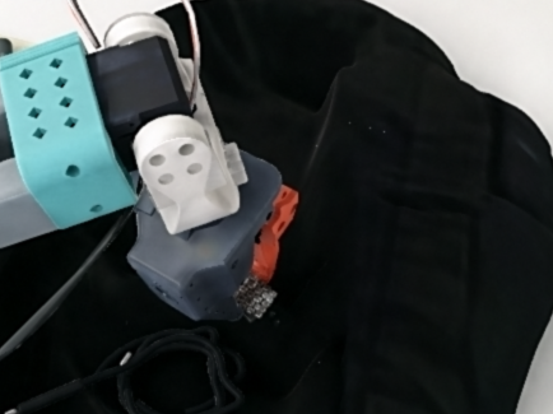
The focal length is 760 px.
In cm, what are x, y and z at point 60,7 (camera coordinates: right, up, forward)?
(-16.0, 14.6, 58.0)

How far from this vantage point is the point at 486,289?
1.246 ft

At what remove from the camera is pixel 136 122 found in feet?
0.771

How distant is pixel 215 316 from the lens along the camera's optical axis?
1.136 ft

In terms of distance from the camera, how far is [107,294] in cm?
41.7

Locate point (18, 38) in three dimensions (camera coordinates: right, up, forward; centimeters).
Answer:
(-18.7, 12.0, 56.2)

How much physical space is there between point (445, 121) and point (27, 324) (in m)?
0.259

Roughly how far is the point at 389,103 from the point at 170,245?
183 mm

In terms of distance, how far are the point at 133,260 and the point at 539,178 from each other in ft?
0.779

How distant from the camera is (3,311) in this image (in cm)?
38.4

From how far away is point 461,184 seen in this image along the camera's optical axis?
405 millimetres

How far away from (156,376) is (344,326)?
107mm

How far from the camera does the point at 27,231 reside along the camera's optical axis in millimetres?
245

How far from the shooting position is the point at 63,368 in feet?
1.266

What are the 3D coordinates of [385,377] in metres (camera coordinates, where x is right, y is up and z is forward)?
(0.051, -0.080, 0.352)

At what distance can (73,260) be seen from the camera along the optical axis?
430 millimetres
